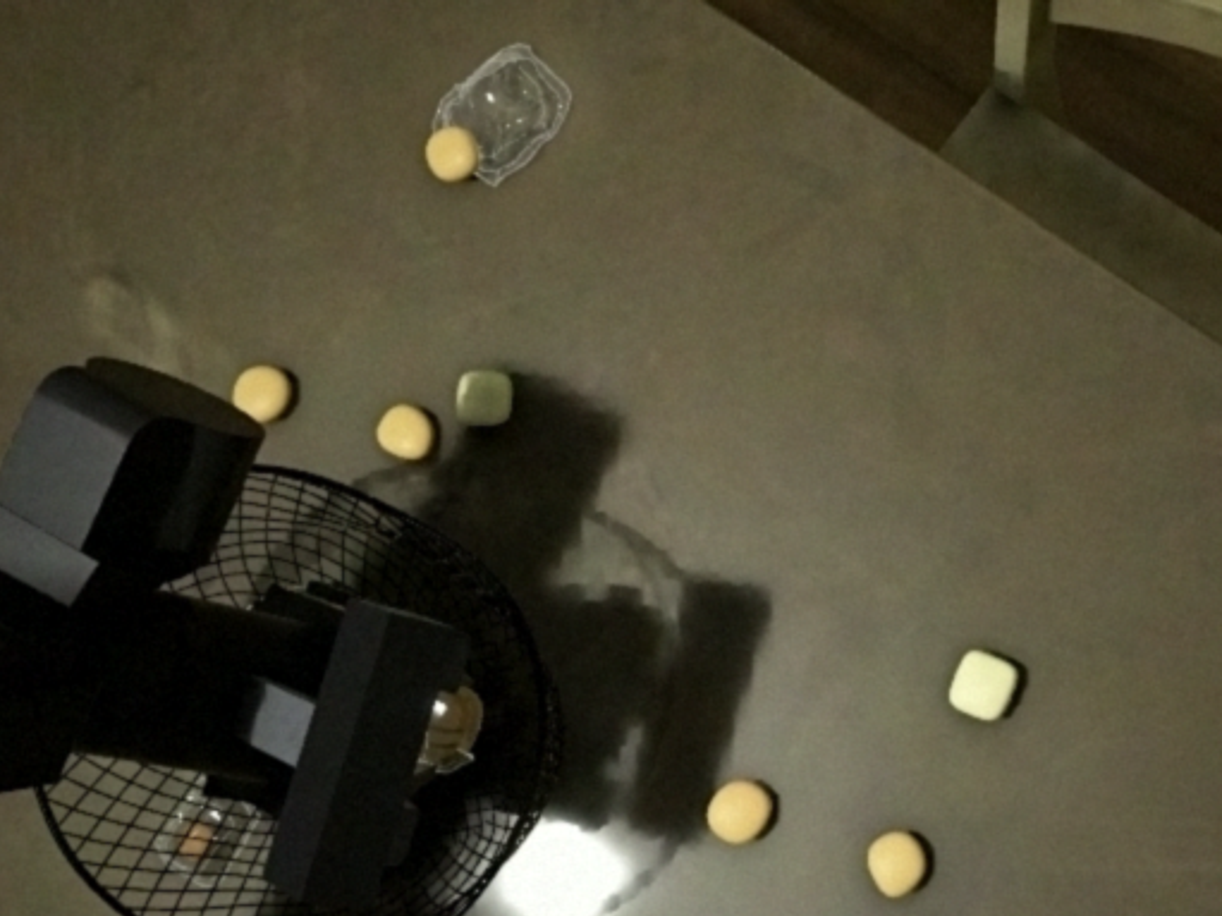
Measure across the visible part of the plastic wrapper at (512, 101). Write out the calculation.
Physical span ~ 4.6 cm
Endpoints: (473, 141), (547, 67)
Apparent span = sqrt((547 - 473)**2 + (141 - 67)**2) = 105 px
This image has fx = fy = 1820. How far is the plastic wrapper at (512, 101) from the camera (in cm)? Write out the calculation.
Depth = focal length * physical span / apparent span = 1820 * 4.6 / 105 = 79.7 cm
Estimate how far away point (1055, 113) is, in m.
1.125
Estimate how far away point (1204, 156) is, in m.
1.667
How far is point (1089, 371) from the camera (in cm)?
72.9
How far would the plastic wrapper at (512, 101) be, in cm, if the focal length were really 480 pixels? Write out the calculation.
Depth = focal length * physical span / apparent span = 480 * 4.6 / 105 = 21.0 cm
